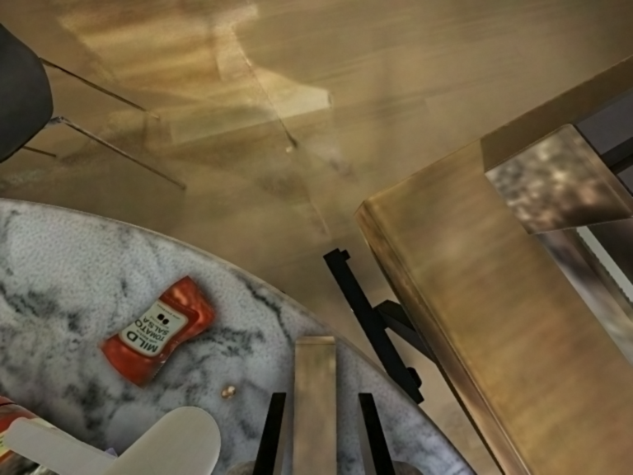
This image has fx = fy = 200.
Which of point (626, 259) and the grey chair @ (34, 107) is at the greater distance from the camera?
the grey chair @ (34, 107)
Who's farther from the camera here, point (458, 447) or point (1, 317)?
point (458, 447)
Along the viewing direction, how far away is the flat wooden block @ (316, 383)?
4.7 in
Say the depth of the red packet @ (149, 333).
5.0 in
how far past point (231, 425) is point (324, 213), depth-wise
31.3 in
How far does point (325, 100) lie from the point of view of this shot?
40.2 in
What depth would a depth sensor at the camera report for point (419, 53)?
42.3 in
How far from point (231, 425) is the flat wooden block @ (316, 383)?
2.6 in
